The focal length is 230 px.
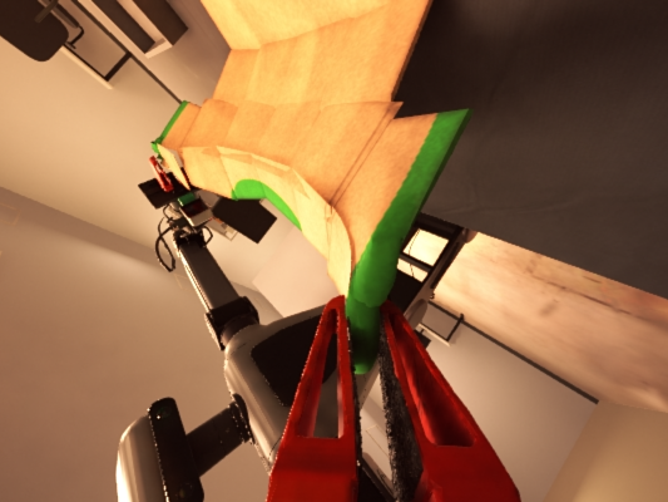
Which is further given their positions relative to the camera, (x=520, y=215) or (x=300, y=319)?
(x=300, y=319)

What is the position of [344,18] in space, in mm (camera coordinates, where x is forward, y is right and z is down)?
(192, 8, -193)

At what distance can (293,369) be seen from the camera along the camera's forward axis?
44.0cm

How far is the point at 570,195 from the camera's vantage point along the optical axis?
21.0cm

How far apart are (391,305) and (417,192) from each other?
50mm

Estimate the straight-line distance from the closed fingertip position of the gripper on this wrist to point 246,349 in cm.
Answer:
46.1

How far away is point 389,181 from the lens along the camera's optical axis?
0.118 m

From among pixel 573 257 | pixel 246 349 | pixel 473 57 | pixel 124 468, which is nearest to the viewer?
pixel 473 57

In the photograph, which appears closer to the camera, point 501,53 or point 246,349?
point 501,53

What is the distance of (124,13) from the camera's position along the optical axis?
0.439 meters

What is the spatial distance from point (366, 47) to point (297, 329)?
0.491 m

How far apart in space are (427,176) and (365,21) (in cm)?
15.9

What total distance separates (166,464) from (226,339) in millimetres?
239

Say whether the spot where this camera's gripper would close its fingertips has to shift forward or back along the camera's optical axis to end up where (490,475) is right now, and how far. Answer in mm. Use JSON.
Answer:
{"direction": "back", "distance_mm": 60}

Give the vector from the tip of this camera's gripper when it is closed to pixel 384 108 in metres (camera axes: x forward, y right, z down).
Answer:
(0.046, 0.020, -0.116)

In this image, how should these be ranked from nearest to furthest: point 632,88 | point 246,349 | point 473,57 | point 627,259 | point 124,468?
point 632,88
point 473,57
point 627,259
point 124,468
point 246,349

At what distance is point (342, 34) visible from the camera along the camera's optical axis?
0.627 feet

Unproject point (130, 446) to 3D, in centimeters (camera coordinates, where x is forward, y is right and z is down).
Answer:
(33.7, -29.8, 28.5)

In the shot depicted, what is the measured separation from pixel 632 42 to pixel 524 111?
0.186 ft

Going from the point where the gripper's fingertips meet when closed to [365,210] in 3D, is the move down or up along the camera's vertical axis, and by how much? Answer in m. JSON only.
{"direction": "up", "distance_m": 0.048}

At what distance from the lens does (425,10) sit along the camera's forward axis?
0.141 metres

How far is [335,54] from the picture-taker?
194 mm

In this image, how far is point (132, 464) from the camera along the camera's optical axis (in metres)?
0.321

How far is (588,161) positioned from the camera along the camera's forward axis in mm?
178

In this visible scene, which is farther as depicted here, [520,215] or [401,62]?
[520,215]

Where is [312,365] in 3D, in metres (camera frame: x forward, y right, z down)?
(0.060, -0.006, 0.030)

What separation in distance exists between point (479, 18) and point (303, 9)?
0.495 feet
